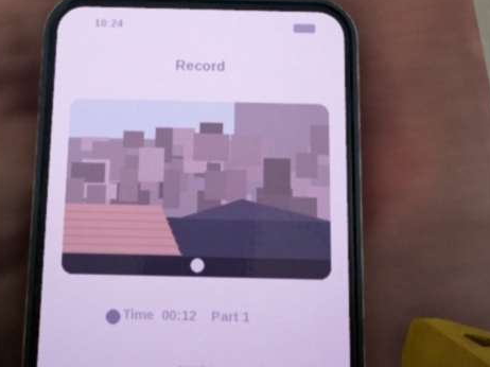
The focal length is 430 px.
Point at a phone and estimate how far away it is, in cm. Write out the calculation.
Position in the image: (162, 127)
Edges: (29, 247), (362, 247)
Apparent size = 362 − 29 = 333 px
Real size ≈ 7.5 cm
Depth = focal length × real size / apparent size = 430 × 7.5 / 333 = 9.7 cm
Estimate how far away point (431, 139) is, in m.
0.108
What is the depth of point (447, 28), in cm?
11.2
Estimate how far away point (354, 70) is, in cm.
10.0
